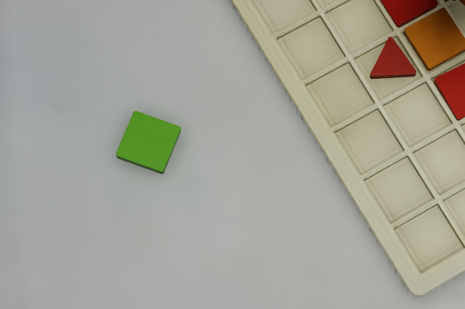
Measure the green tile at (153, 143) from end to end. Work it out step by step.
Real size ≈ 2.6 cm
Endpoints: (124, 132), (172, 151)
Size in pixels = sqrt((172 - 124)^2 + (151 - 132)^2) = 52 px
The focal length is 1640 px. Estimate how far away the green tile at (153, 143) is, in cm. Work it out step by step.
Distance from the camera = focal length * real size / size in pixels = 1640 * 2.6 / 52 = 82.0 cm
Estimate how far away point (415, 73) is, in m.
0.85
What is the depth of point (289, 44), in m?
0.86
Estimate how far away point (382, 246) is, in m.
0.82
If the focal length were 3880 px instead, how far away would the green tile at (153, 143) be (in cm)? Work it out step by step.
Distance from the camera = focal length * real size / size in pixels = 3880 * 2.6 / 52 = 194.0 cm
